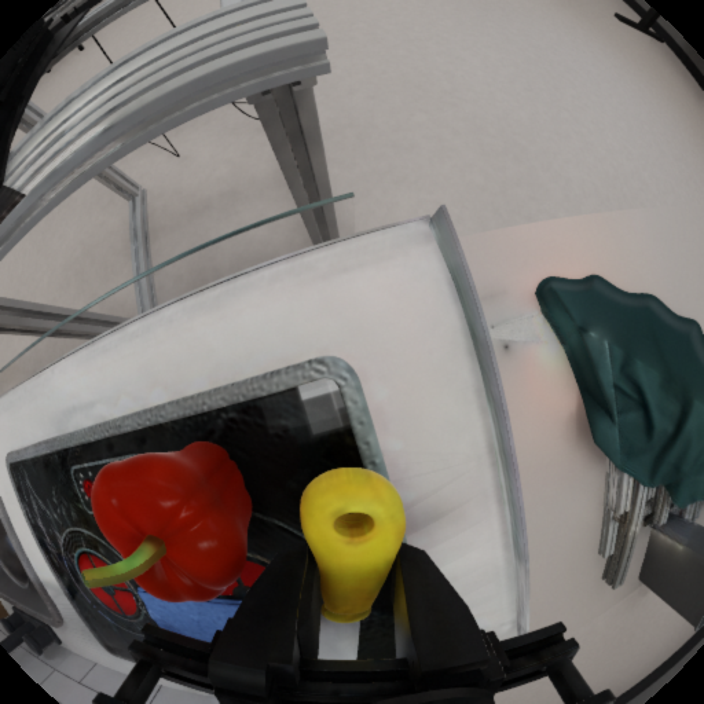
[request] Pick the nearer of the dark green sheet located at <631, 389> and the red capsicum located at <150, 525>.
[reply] The red capsicum
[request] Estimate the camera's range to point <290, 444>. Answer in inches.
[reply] About 4.6 inches
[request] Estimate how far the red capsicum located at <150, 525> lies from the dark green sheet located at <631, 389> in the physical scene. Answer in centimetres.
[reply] About 83.7 centimetres
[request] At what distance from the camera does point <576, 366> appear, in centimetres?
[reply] About 62.2 centimetres
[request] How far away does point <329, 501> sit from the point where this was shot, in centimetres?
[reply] About 6.8 centimetres
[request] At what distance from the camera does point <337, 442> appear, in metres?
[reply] About 0.116 metres
